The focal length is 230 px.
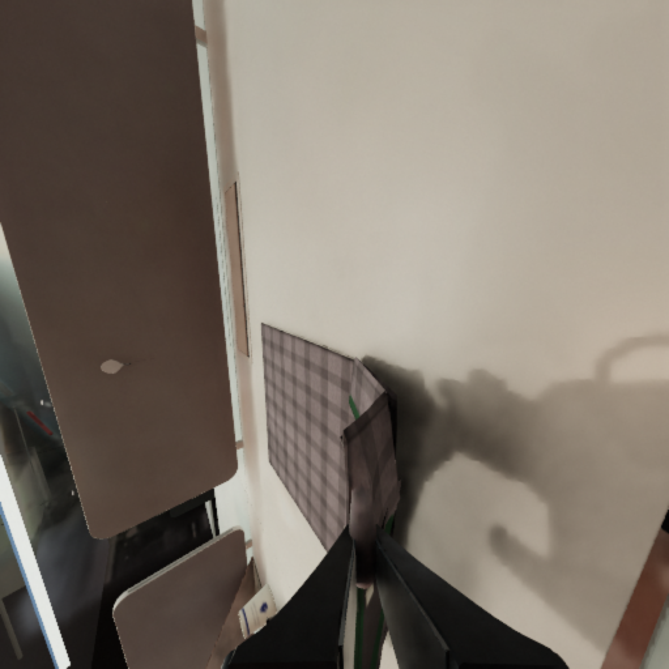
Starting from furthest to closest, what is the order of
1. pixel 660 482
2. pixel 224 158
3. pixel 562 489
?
pixel 224 158 → pixel 562 489 → pixel 660 482

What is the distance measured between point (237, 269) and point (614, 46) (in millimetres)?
553

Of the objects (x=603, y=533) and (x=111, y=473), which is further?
(x=111, y=473)

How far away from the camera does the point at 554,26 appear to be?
10.8cm

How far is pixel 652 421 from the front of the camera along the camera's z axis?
0.331 feet

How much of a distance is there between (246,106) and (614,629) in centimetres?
65.9

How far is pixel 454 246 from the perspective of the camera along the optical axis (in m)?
0.156

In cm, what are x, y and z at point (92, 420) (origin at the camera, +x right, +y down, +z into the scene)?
(-51.2, 18.1, 49.1)

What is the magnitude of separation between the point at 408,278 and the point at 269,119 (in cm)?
33.3

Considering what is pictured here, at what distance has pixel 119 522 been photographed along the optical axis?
1.817 feet

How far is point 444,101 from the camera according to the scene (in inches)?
5.87

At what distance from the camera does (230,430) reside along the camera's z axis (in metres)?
0.682

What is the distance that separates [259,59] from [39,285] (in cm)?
52.5

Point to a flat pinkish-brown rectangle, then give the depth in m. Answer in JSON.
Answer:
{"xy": [238, 305], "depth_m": 0.560}

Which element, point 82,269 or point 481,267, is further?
point 82,269

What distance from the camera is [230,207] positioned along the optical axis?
0.510 m

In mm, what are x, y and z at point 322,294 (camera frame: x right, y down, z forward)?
(-15, -49, 284)

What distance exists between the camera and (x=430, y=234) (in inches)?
6.61
